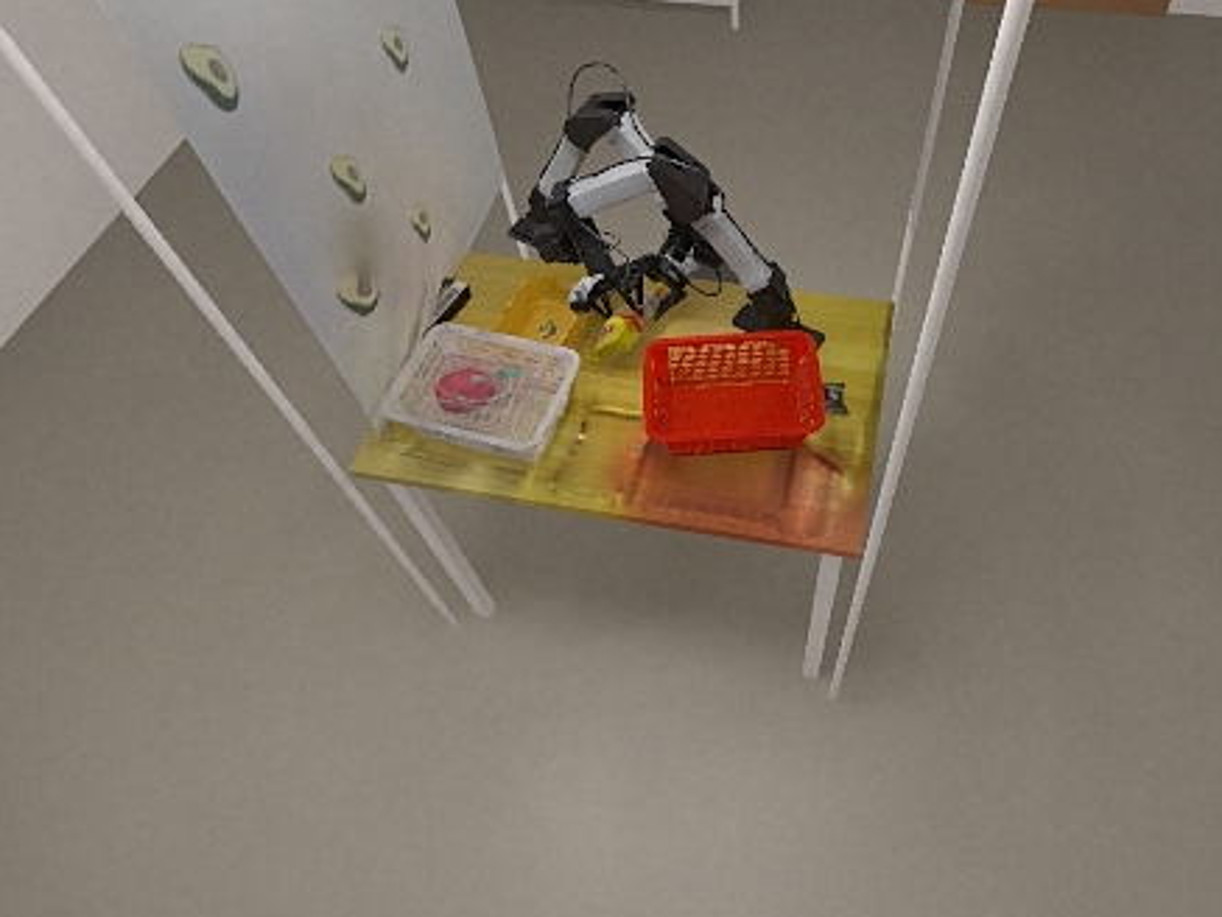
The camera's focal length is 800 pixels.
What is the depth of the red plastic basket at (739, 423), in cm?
150.6
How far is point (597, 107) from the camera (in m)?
1.549
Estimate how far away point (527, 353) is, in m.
1.596
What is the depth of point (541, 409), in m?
1.629
